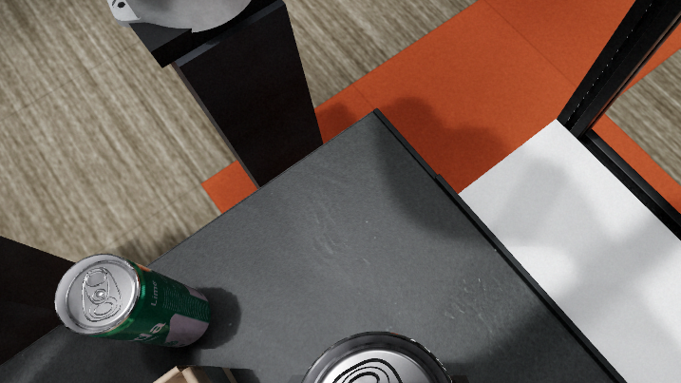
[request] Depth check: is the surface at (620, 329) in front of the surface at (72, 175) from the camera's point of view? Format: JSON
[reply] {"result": true}
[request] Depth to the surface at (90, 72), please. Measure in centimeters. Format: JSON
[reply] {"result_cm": 142.8}
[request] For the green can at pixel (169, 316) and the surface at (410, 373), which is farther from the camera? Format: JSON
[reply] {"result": "green can at pixel (169, 316)"}
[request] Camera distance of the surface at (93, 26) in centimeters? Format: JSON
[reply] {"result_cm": 149.1}
